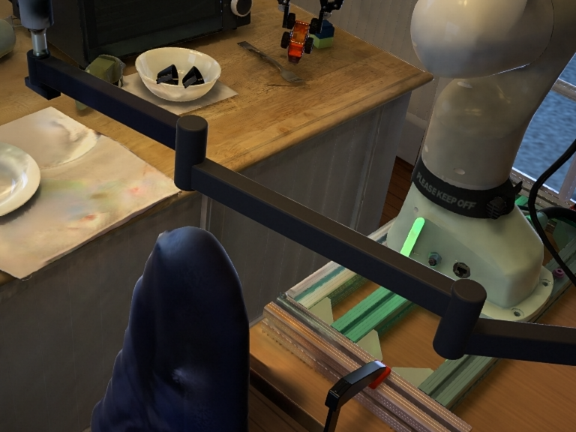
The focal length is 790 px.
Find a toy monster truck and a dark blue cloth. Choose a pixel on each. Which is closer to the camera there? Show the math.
Toy monster truck: pixel (297, 49), depth ≈ 134.1 cm
Dark blue cloth: pixel (170, 380), depth ≈ 72.8 cm
Comparison: 72.8 < 134.1
Closer to the camera: dark blue cloth
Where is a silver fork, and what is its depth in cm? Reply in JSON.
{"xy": [291, 77], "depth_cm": 138.8}
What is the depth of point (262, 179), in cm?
130.4
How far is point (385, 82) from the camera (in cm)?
142.0
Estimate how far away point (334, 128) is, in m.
1.36
